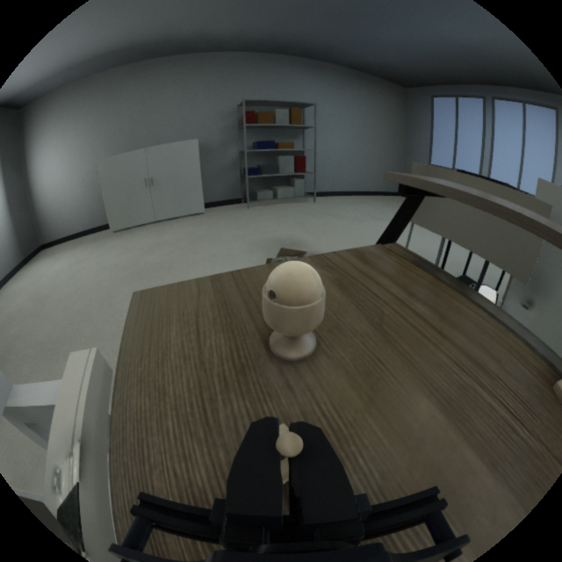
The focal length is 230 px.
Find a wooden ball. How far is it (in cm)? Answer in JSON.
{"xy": [281, 285], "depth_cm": 15.4}
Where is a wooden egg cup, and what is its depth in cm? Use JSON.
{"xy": [291, 342], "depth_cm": 18.7}
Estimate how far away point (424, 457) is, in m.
0.101
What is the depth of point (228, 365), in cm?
18.0
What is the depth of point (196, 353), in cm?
19.0
